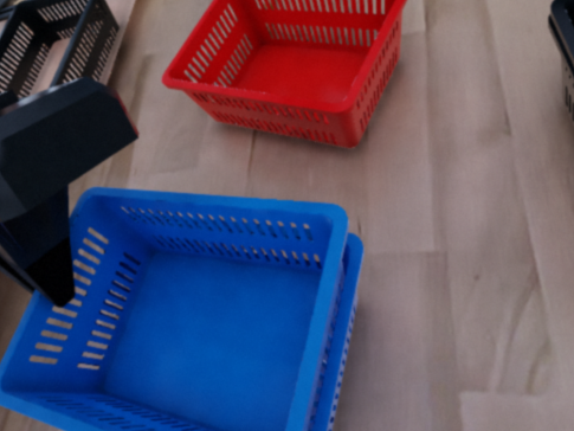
**Which is further into the scene, the red basket seen at [302, 100] or the spot at [167, 36]?**
the spot at [167, 36]

**Estimate the camera's range to the spot at [234, 413].**
Looks like 9.1 in.

**How far into the scene is the spot at [541, 409], counting from the camera?**
The camera is 8.8 in from the spot at [541, 409].

